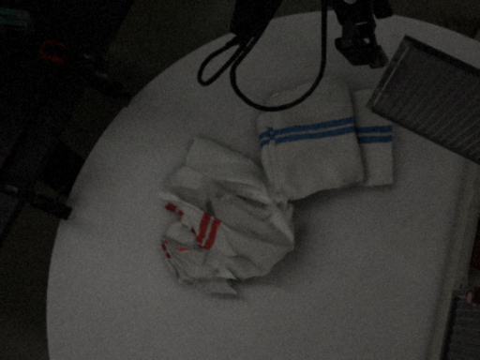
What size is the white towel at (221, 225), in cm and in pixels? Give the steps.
True size ≈ 20.8 cm
Edges: (183, 284), (261, 167)
Apparent size = sqrt((261 - 183)^2 + (284 - 167)^2) = 141 px
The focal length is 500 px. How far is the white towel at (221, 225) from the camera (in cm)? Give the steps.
Depth = focal length * true size / apparent size = 500 * 20.8 / 141 = 73.8 cm
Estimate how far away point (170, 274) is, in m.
0.743
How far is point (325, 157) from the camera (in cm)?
72.6
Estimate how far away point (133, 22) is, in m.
1.666
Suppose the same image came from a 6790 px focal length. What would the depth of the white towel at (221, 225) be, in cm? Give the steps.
Depth = focal length * true size / apparent size = 6790 * 20.8 / 141 = 1001.6 cm
